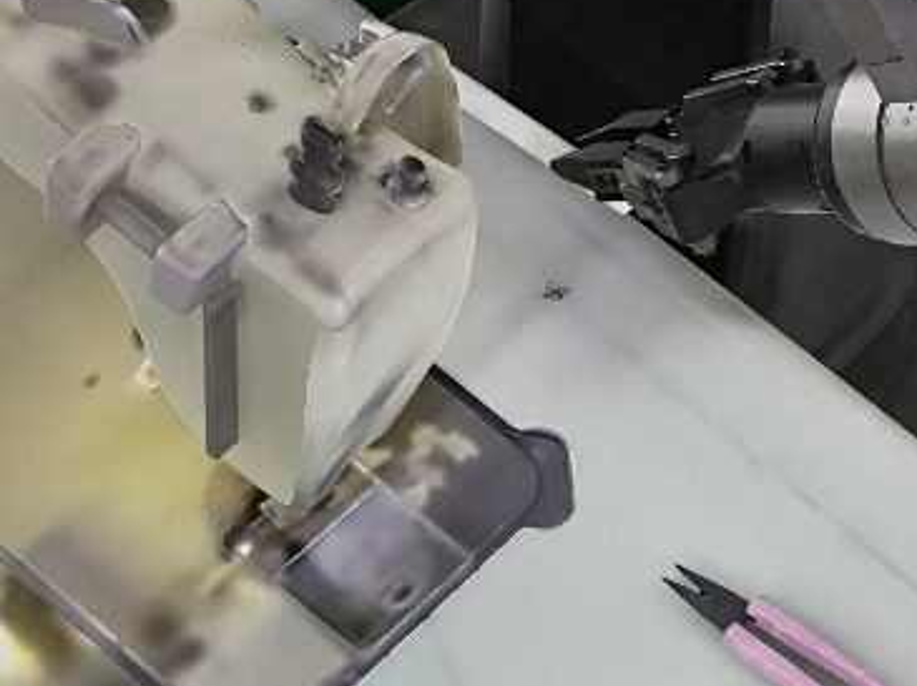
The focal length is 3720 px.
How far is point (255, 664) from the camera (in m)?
1.42
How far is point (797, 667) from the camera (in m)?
1.46
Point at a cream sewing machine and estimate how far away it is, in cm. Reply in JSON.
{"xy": [232, 239], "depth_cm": 127.4}
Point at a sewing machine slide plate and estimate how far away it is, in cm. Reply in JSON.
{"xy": [388, 539], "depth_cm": 146.6}
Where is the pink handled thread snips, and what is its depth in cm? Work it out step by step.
Location: (785, 674)
Edge pixels: (762, 673), (797, 621)
Apparent span = sqrt((797 - 762)^2 + (673 - 621)^2) = 63 px
Actual span ≈ 2.5 cm
Depth = focal length * actual span / apparent span = 3720 * 2.5 / 63 = 147.6 cm
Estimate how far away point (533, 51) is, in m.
1.88
